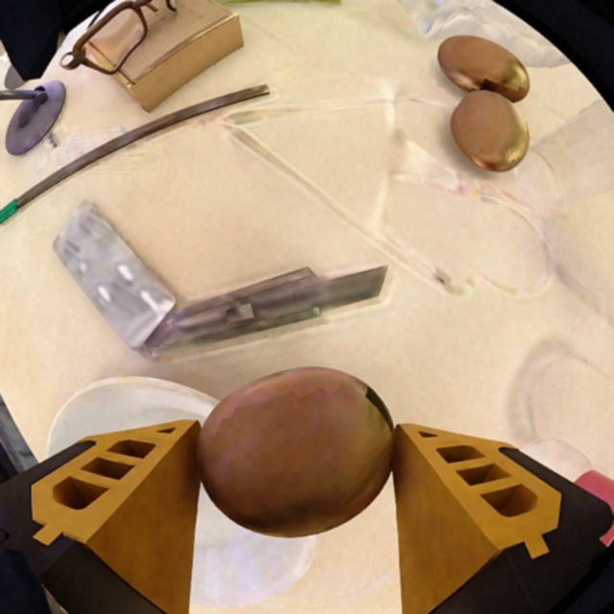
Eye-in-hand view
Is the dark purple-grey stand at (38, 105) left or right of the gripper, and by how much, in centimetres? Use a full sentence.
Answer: Compared with the fingertips, the dark purple-grey stand at (38, 105) sits off to the side by 24.2 cm to the left.
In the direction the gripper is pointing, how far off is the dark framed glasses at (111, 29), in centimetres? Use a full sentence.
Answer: Ignoring sideways offset, the dark framed glasses at (111, 29) is ahead of the fingertips along the gripper's pointing direction by 10.1 cm.
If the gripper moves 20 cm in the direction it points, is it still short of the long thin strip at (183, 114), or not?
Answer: No.
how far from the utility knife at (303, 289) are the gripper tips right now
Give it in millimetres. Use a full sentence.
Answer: Right now, the utility knife at (303, 289) is 105 mm from the gripper tips.
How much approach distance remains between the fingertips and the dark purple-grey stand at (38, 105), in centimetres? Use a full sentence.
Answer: The approach-axis offset between the TCP and the dark purple-grey stand at (38, 105) is 14.9 cm.
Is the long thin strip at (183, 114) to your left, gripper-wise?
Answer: Yes.
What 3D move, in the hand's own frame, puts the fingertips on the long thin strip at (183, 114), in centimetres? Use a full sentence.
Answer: Measured from the fingertips in the tool frame, the long thin strip at (183, 114) lies 8.4 cm to the left, 13.2 cm up and 14.5 cm forward.
